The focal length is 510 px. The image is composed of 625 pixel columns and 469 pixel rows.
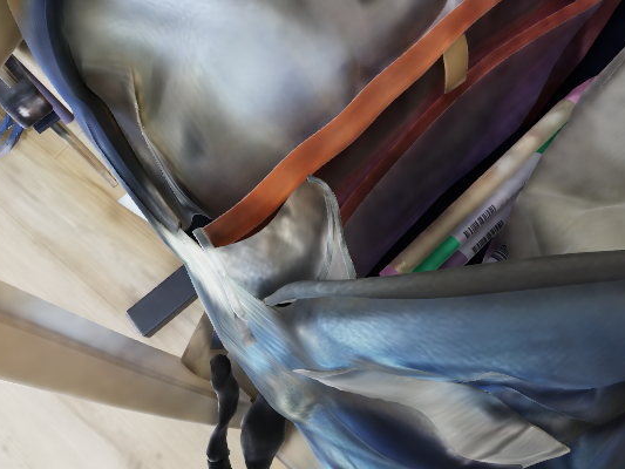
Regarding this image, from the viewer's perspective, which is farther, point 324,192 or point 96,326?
point 96,326

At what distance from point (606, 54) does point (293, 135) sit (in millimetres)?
218

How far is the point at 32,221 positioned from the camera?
1.068 metres

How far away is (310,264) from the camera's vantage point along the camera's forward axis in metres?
0.171

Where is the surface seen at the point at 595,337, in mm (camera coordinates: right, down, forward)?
(53, 19, 96)

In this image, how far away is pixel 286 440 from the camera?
0.450 metres

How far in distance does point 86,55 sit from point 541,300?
0.137 m

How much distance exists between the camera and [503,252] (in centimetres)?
23.3

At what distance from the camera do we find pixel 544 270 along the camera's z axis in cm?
9.3

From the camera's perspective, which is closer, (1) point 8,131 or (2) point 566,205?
(2) point 566,205

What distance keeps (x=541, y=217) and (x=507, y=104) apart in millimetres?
150

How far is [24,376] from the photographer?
0.716 feet

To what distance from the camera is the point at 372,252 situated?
1.110 ft

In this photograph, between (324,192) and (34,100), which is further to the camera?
(34,100)

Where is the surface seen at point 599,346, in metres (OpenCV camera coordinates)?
(0.054, 0.021, 0.096)

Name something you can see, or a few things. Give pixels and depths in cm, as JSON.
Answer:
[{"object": "green pencil", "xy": [507, 192], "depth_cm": 24.2}, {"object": "purple pencil", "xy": [491, 224], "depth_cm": 23.8}]

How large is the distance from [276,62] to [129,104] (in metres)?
0.052

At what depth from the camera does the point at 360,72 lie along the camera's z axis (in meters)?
0.209
